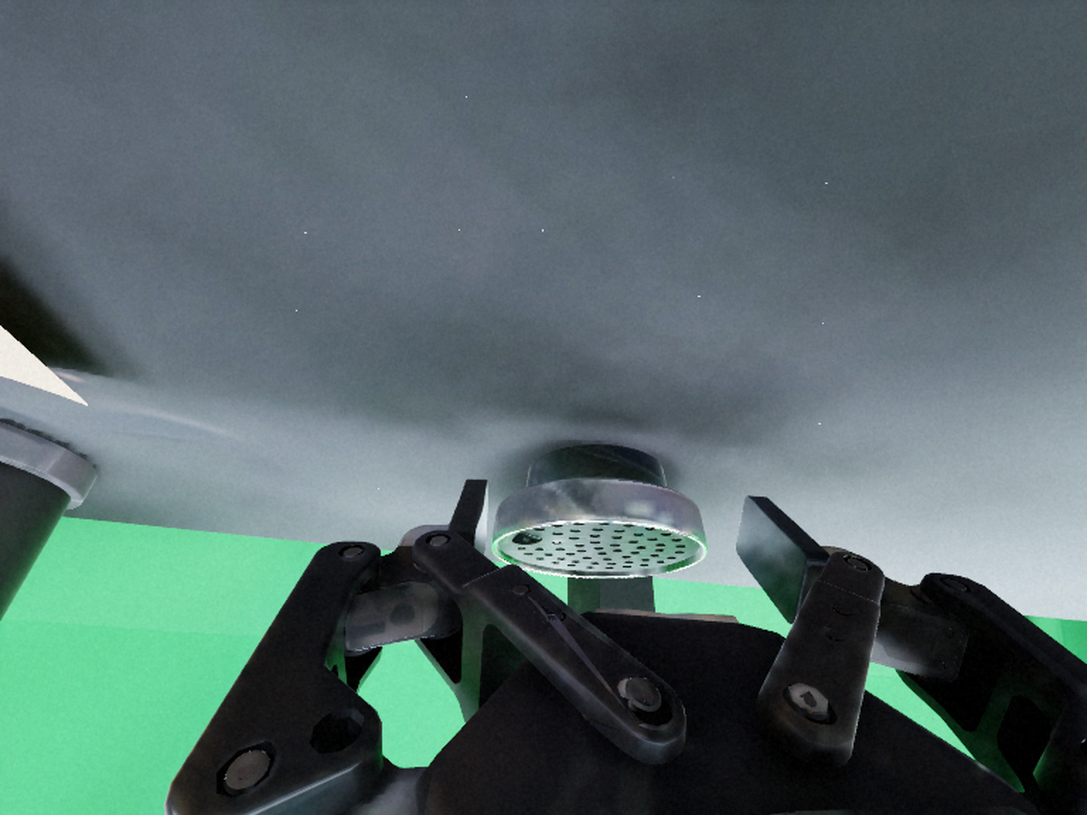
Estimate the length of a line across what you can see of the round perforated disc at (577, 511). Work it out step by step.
Physical span ≈ 7.8 cm
Edge pixels: (497, 511), (698, 511)
Span in the image = 698 - 497 = 201 px
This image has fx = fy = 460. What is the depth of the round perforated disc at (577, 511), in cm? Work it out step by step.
Depth = focal length * physical span / span in the image = 460 * 7.8 / 201 = 17.9 cm
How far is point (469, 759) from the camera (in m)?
0.062
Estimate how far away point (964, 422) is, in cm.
16.5
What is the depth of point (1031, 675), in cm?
8.3
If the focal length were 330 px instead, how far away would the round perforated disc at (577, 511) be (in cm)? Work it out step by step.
Depth = focal length * physical span / span in the image = 330 * 7.8 / 201 = 12.8 cm
